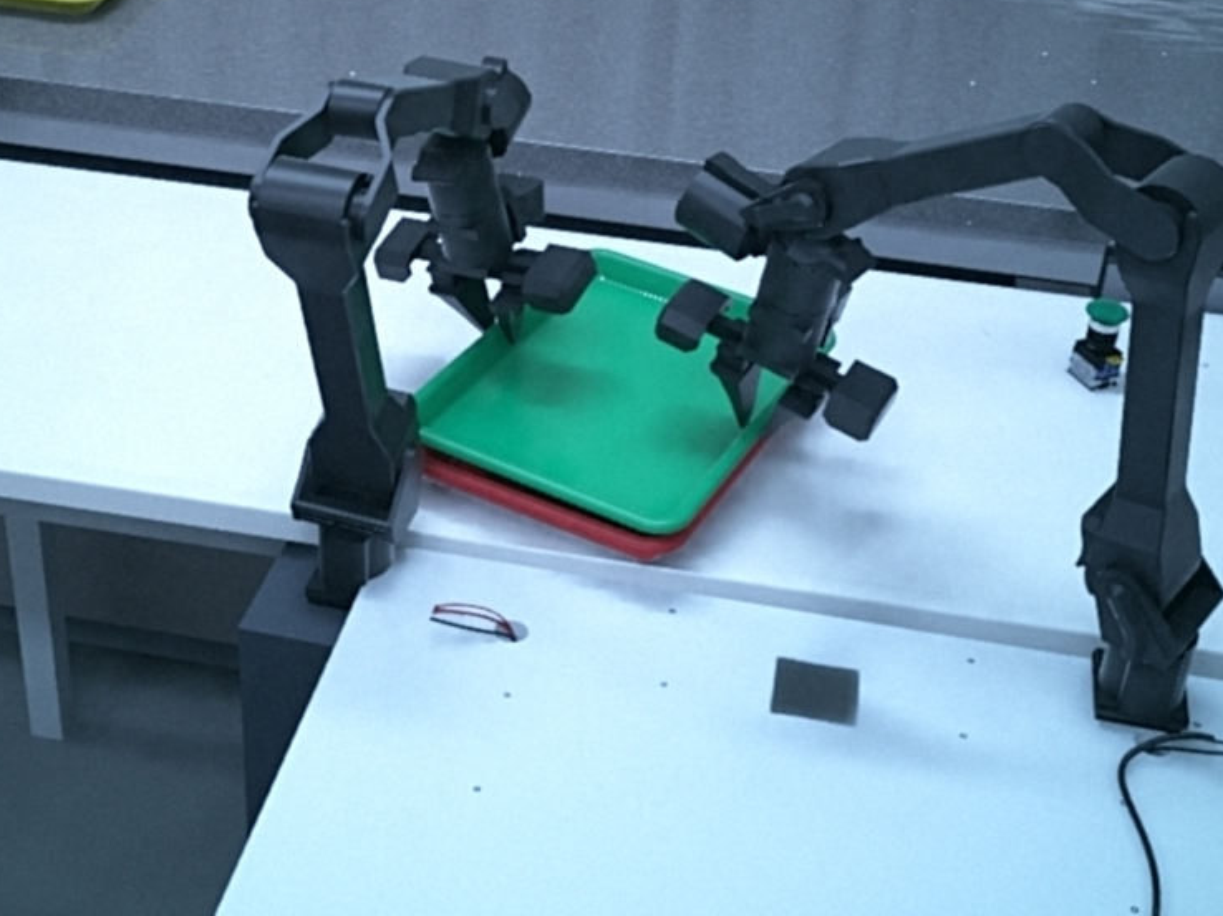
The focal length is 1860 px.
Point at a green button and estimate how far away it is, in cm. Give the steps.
Location: (1102, 325)
Opposite edges: (1088, 389), (1112, 300)
Size in pixels = √((1112 - 1088)² + (389 - 300)²) = 92 px
Actual size ≈ 8.3 cm
Depth = focal length × actual size / size in pixels = 1860 × 8.3 / 92 = 167.8 cm
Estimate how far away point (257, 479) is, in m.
1.489
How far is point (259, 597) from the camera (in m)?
1.428
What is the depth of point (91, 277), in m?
1.750
